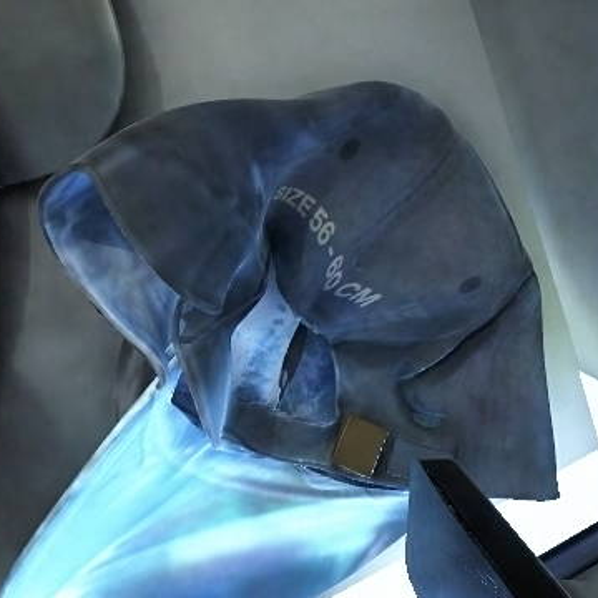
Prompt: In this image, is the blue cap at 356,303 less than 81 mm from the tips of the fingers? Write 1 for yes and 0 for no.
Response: 0

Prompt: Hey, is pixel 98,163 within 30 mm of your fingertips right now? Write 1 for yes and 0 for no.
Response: 0

